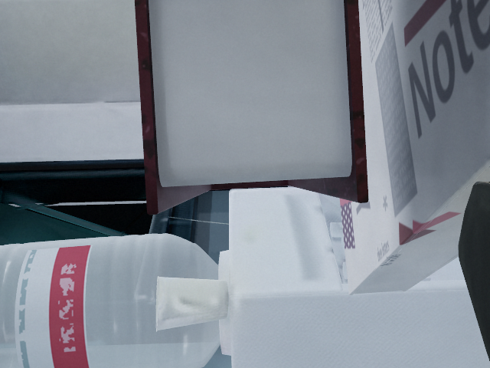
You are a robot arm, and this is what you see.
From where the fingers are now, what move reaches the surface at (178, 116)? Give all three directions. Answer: 0.4 centimetres to the left, 0.7 centimetres up, 2.6 centimetres forward
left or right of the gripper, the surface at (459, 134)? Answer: right
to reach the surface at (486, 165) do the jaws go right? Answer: yes
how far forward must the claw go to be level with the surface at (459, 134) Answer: 9.5 centimetres
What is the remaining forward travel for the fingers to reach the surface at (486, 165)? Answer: 7.6 centimetres
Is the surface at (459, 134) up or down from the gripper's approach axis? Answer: down
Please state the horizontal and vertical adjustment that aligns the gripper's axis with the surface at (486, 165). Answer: 8.2 centimetres to the right, 2.6 centimetres down
